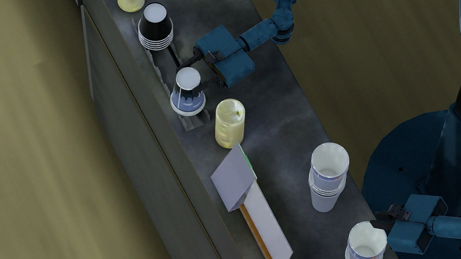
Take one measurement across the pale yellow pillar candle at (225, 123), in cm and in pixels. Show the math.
Physical span ≈ 7.2 cm
Edge pixels: (215, 123), (244, 123)
Apparent span = 244 − 215 = 29 px
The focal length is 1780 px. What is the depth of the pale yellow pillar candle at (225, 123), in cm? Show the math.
Distance from the camera = focal length × physical span / apparent span = 1780 × 7.2 / 29 = 441.9 cm
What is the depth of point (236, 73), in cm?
445.1
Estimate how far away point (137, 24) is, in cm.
469.9
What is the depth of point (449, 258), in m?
5.279
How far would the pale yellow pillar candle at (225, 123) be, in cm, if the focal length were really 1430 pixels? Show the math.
Distance from the camera = focal length × physical span / apparent span = 1430 × 7.2 / 29 = 355.0 cm
